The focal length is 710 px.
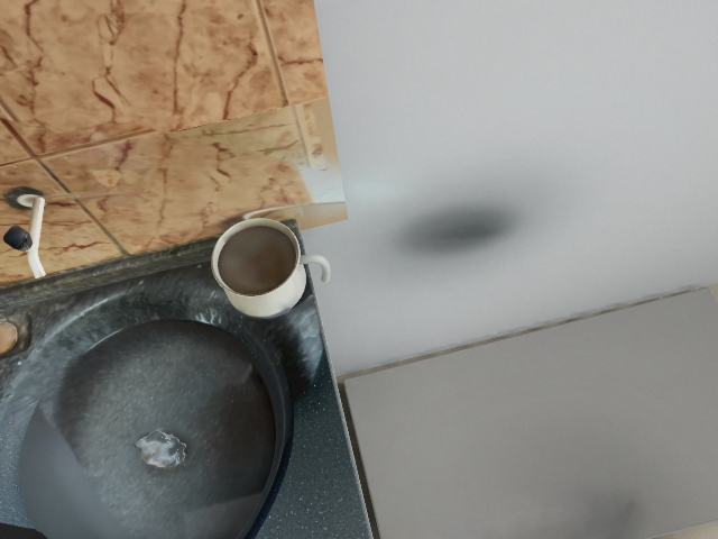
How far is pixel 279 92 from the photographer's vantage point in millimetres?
935

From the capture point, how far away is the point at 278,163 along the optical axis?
1.072 m

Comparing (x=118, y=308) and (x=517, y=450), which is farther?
(x=517, y=450)

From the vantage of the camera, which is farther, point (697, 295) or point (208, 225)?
point (697, 295)

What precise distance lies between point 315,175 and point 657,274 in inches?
47.00

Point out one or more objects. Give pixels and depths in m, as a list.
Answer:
- cream container (255,248): 1.150 m

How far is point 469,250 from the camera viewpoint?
59.65 inches

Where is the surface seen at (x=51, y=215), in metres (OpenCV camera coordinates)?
(-0.454, -0.080, 1.055)

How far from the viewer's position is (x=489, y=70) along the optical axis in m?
1.003

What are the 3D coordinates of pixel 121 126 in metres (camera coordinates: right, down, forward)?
(-0.306, -0.185, 0.922)

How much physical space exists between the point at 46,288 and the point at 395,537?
41.95 inches

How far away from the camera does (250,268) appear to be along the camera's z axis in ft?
3.718

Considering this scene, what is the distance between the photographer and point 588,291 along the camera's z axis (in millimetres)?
1913

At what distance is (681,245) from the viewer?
1772 millimetres

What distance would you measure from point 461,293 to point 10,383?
39.06 inches

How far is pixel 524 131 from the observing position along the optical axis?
1161mm

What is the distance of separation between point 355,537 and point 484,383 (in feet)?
3.283

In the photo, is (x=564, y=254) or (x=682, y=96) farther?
(x=564, y=254)
